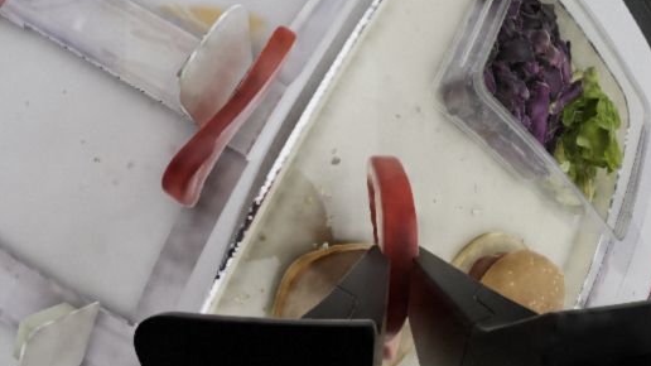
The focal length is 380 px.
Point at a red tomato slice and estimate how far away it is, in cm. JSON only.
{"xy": [396, 191], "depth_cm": 10.3}
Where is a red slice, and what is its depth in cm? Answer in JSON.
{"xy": [194, 169], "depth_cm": 12.3}
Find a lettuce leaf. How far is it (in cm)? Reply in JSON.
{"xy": [594, 130], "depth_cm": 22.6}
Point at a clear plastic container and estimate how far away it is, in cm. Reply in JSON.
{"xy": [509, 143], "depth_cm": 20.3}
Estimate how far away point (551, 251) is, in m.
0.268
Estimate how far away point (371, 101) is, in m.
0.200
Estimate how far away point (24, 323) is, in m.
0.109
